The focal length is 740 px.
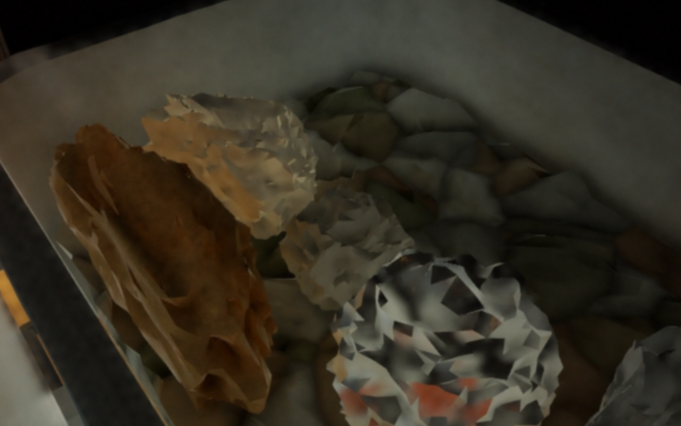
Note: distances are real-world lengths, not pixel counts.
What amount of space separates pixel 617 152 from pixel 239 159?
17.1 cm

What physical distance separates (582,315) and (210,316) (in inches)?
5.94

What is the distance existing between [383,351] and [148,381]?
0.443ft

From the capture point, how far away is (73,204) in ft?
1.024

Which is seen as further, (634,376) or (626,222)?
(626,222)

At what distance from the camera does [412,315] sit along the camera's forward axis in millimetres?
233

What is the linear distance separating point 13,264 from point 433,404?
13.9 cm

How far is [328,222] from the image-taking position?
28.7 centimetres

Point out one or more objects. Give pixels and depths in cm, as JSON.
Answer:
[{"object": "crumpled brown paper", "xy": [163, 209], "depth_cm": 28.7}]

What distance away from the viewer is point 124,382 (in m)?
0.201

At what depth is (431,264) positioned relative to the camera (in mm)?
235

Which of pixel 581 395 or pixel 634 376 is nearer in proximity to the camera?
pixel 634 376

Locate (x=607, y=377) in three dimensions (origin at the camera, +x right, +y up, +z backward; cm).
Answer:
(9.9, -6.1, -27.4)

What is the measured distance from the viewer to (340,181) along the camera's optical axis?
367mm

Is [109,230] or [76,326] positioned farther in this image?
[109,230]

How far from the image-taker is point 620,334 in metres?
0.285

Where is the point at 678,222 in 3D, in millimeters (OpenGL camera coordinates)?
(149, -4, -324)

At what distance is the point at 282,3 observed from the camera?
40.0 cm
